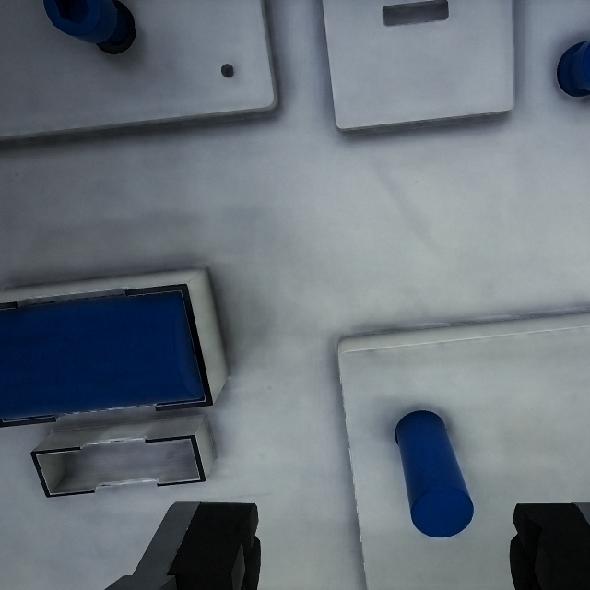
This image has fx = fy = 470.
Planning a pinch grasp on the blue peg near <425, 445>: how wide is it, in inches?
0.6 in
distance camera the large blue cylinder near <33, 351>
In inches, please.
4.8 in
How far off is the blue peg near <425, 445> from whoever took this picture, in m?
0.133 m
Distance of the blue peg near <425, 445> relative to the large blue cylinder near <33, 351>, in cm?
10.9 cm
